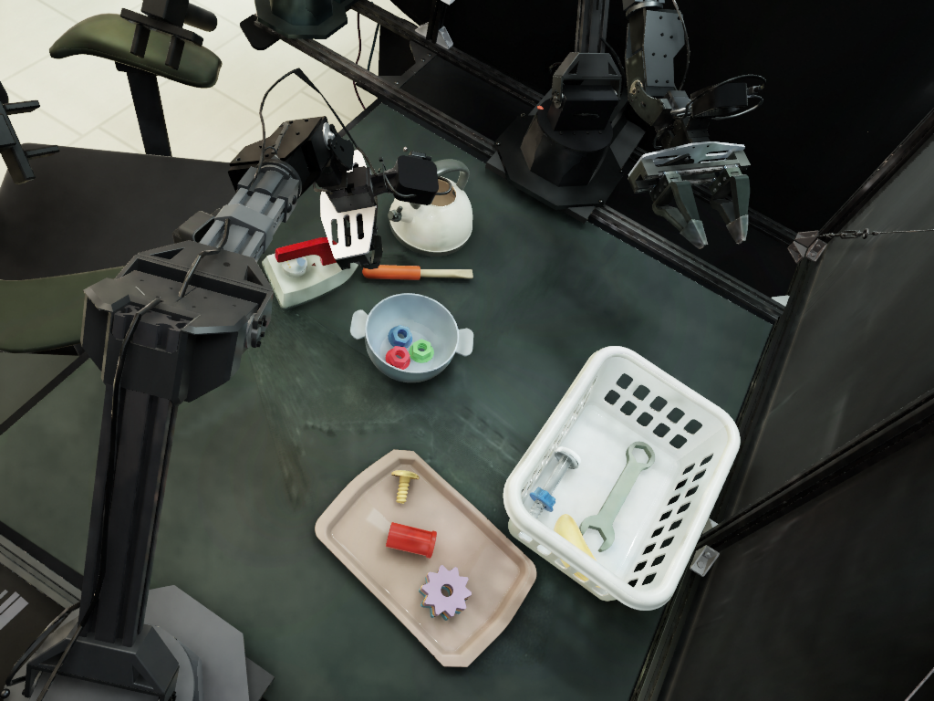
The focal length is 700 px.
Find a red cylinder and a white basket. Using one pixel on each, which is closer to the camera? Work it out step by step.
Red cylinder: pixel (395, 540), depth ~ 76.9 cm
White basket: pixel (593, 425), depth ~ 92.6 cm
Compare the depths: 76.9 < 92.6
Closer to the camera: red cylinder
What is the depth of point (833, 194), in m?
1.115
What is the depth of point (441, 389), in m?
0.913
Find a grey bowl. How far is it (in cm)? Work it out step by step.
Pixel: (396, 312)
Opposite edges: (384, 299), (441, 371)
Size in pixels = sqrt((441 - 384)**2 + (371 - 299)**2) = 92 px
True size ~ 12.3 cm
Distance from the camera = focal length * true size / size in pixels = 700 * 12.3 / 92 = 93.6 cm
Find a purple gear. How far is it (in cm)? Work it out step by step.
Pixel: (435, 588)
Opposite edges: (421, 588), (471, 594)
Size in pixels = sqrt((471 - 421)**2 + (594 - 588)**2) = 50 px
True size ~ 5.4 cm
Distance from the camera = focal length * true size / size in pixels = 700 * 5.4 / 50 = 75.6 cm
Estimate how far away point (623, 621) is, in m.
0.803
